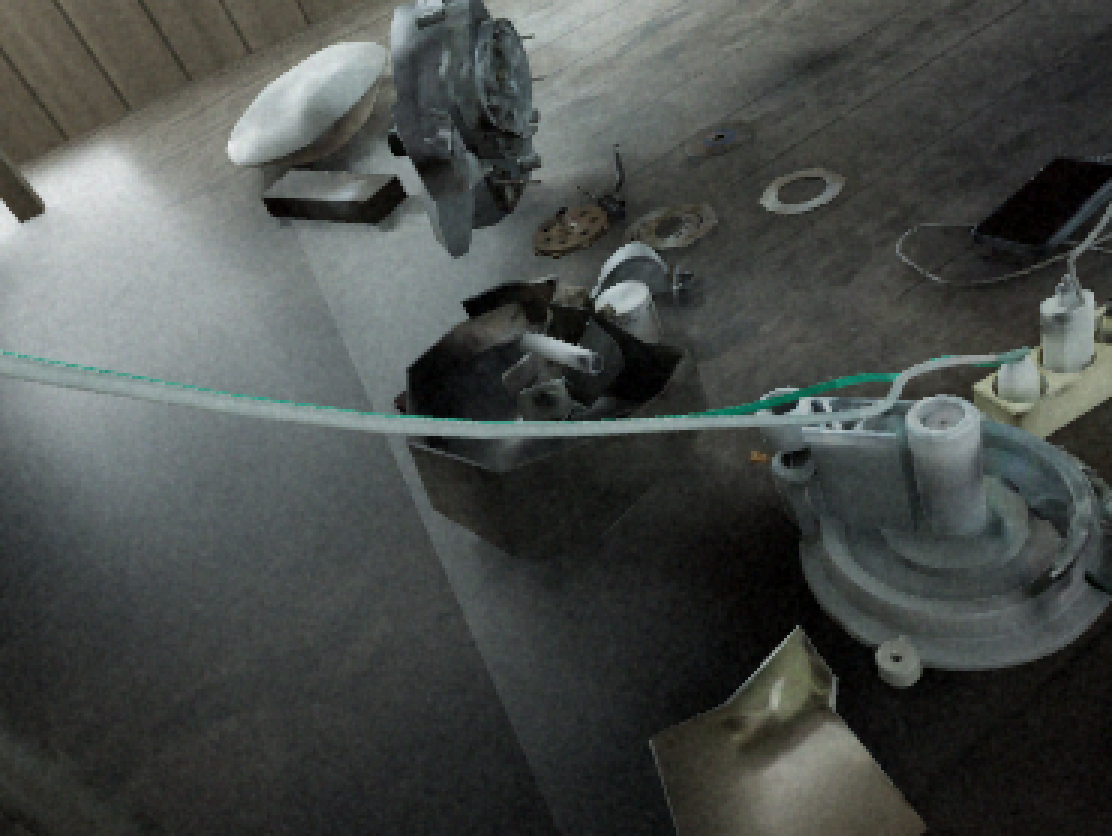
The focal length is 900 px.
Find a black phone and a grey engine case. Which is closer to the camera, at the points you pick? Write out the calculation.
Black phone: at (1050, 215), depth ≈ 86.0 cm
Grey engine case: at (885, 509), depth ≈ 57.3 cm
Comparison: 57.3 < 86.0
Closer to the camera: grey engine case
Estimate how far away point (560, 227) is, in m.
1.176
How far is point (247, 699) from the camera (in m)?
0.753
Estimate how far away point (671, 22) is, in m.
1.704
